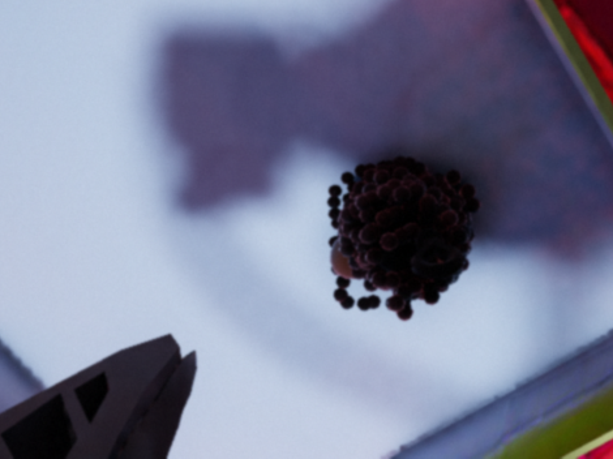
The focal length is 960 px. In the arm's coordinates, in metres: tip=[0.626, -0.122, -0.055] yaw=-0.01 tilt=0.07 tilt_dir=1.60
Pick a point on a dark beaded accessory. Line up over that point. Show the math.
Dark beaded accessory: pixel (410, 243)
Spot straight below the gripper: (411, 255)
Gap right in the picture ≈ -0.001 m
Gap up in the picture ≈ 0.003 m
Picture right, in the arm's axes = (cos(yaw), sin(yaw)) = (cos(-0.01), sin(-0.01)) = (1.000, -0.010)
Picture up, in the arm's axes = (-sin(yaw), cos(yaw)) = (0.010, 1.000)
Move = gap right · picture right + gap up · picture up = -0.001 · (1.000, -0.010) + 0.003 · (0.010, 1.000) = (-0.001, 0.003) m
New position = tip + move = (0.626, -0.122) + (-0.001, 0.003) = (0.625, -0.119) m
Length of the move = √((-0.001)² + 0.003²) = 0.003 m
Lined up before moving (within 0.02 m)? 0.003 < 0.02, so yes
